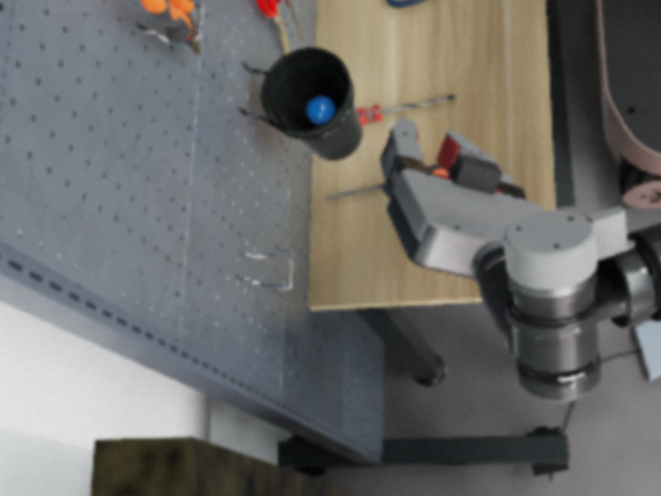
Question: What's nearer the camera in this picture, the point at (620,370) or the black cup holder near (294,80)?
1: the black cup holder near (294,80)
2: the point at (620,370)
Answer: 1: the black cup holder near (294,80)

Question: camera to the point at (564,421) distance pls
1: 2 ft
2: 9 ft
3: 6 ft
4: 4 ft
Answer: 3: 6 ft

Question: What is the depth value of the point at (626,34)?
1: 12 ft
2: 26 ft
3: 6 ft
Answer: 3: 6 ft

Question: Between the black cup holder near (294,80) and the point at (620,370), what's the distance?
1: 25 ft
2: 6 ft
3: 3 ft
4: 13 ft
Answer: 3: 3 ft

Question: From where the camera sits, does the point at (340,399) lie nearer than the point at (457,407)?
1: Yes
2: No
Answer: 1: Yes

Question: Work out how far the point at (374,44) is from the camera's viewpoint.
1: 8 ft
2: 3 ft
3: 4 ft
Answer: 3: 4 ft

